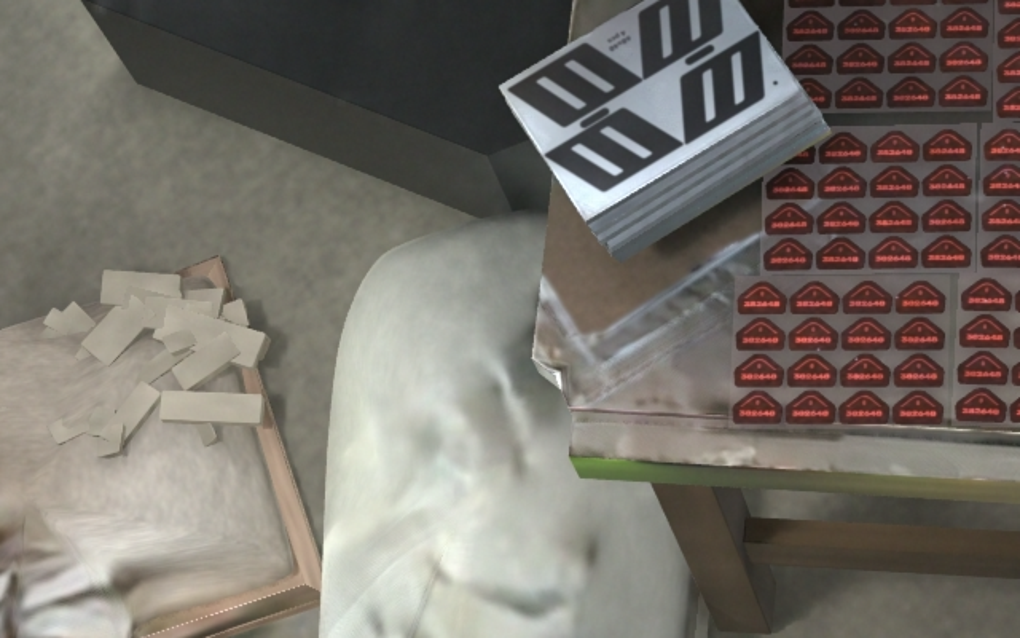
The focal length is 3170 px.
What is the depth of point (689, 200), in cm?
236.7
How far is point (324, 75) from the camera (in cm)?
319.7
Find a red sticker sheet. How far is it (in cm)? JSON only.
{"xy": [805, 322], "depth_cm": 239.5}
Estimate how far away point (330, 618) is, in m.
3.108
